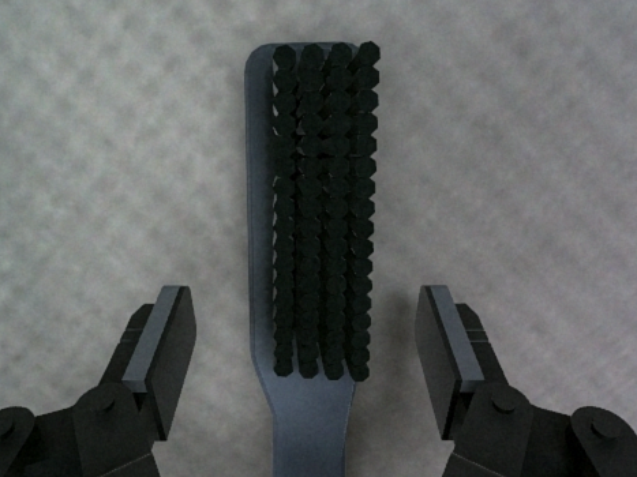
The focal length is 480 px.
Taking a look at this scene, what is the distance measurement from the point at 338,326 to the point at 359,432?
0.232ft

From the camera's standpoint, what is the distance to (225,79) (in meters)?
0.14

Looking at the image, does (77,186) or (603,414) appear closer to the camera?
(603,414)

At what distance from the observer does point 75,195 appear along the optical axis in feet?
0.50

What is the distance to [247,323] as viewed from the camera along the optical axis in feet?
0.55

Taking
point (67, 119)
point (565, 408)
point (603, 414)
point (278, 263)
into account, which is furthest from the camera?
point (565, 408)

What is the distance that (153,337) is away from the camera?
11.8cm

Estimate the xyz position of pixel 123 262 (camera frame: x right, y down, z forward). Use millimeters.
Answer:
(-66, 8, 160)

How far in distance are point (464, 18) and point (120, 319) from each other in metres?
0.15

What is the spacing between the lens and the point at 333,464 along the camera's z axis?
6.67 inches

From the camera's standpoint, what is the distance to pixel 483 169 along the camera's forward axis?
0.15 m

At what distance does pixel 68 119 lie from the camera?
147mm

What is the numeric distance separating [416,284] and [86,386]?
4.89 inches

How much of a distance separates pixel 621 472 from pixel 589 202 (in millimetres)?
92

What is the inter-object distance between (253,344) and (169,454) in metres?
0.07

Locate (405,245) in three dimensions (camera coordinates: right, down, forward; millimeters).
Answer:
(29, 3, 160)

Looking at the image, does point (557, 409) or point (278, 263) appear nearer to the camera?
point (278, 263)

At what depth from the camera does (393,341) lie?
6.69 inches

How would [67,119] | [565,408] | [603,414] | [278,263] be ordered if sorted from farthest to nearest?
[565,408] > [67,119] > [278,263] > [603,414]

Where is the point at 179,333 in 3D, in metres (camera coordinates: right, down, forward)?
(-0.038, 0.026, 0.129)

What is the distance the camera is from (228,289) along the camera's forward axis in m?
0.16

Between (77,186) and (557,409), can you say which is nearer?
(77,186)
